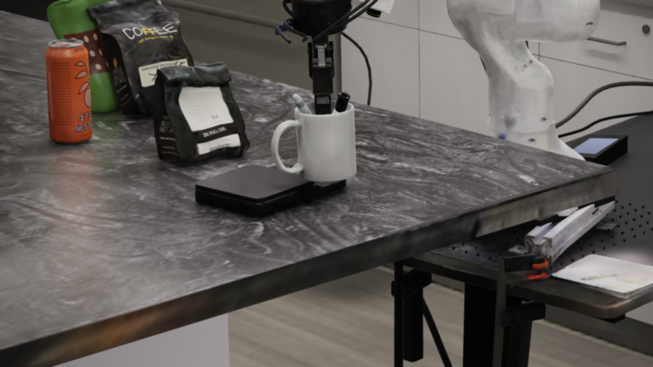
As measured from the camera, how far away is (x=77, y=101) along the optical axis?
10.948ft

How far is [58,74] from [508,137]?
28.94 inches

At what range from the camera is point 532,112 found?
3501mm

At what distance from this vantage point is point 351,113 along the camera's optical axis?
2982mm

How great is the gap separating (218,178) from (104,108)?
1.741 feet

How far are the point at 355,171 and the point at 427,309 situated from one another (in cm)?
99.2

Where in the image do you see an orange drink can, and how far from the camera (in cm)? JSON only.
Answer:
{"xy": [73, 123], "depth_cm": 334.4}

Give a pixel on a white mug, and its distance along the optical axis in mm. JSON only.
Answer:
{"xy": [322, 132], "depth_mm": 2966}

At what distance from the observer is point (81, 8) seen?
3.530 meters

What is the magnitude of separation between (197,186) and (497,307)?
0.613 meters

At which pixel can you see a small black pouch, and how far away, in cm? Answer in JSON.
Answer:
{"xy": [189, 127], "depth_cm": 323.4}

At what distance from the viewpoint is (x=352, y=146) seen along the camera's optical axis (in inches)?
117.93

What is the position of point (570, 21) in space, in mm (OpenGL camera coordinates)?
(384, 256, -3426)

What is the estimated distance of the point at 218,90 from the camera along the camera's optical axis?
3284 millimetres

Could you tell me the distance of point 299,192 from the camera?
303.1 centimetres

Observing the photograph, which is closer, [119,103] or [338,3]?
[338,3]

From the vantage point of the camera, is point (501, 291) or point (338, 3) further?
point (501, 291)

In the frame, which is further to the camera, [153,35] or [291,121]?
[153,35]

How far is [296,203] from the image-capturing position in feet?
9.940

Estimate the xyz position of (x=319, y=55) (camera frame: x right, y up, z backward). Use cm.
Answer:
(-0.9, 17.4, -296.6)
